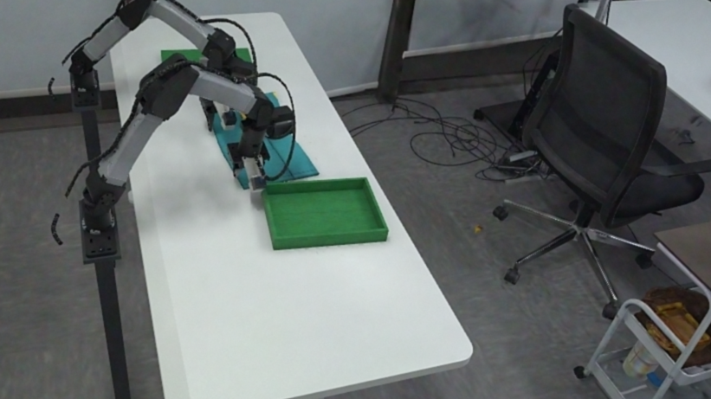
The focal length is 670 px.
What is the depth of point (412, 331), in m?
1.461
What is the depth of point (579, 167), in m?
2.320
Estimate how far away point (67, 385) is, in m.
2.143
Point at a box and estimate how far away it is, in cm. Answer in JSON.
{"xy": [339, 217], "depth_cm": 172.0}
